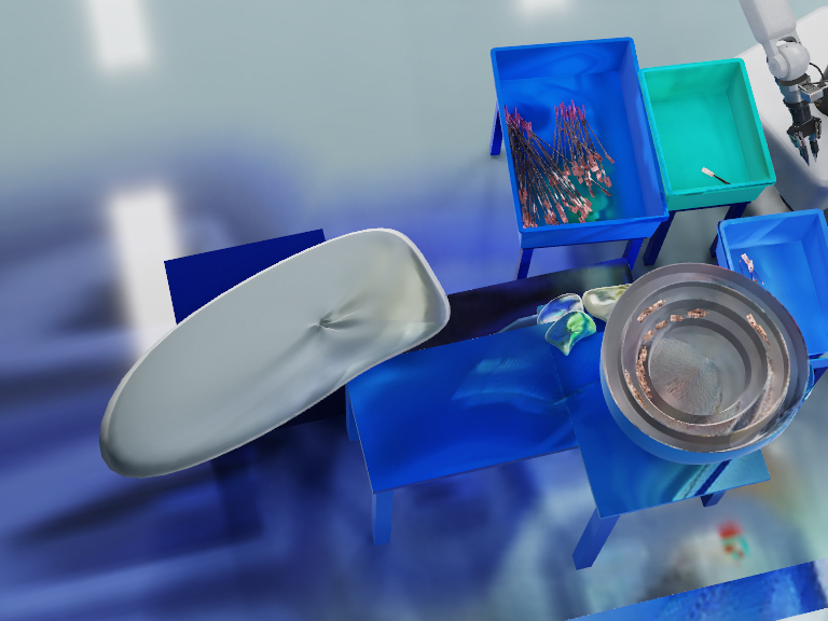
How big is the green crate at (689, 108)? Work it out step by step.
Actual size ≈ 42.2 cm
Endpoints: (692, 62), (724, 204)
Apparent size = √((724 − 692)² + (204 − 62)²) = 146 px
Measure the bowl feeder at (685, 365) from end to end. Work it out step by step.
Actual size ≈ 51.5 cm
Endpoints: (602, 390), (802, 332)
Apparent size = √((802 − 602)² + (390 − 332)²) = 208 px
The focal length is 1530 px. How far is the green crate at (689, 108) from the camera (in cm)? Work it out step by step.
Distance = focal length × actual size / apparent size = 1530 × 42.2 / 146 = 442.2 cm
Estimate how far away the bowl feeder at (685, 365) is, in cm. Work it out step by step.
Distance = focal length × actual size / apparent size = 1530 × 51.5 / 208 = 378.8 cm
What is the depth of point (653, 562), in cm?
436.7
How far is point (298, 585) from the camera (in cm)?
430.7
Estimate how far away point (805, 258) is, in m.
4.33
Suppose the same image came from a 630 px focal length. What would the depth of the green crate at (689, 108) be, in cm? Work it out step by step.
Distance = focal length × actual size / apparent size = 630 × 42.2 / 146 = 182.1 cm
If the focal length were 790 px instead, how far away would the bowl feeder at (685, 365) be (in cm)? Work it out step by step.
Distance = focal length × actual size / apparent size = 790 × 51.5 / 208 = 195.6 cm
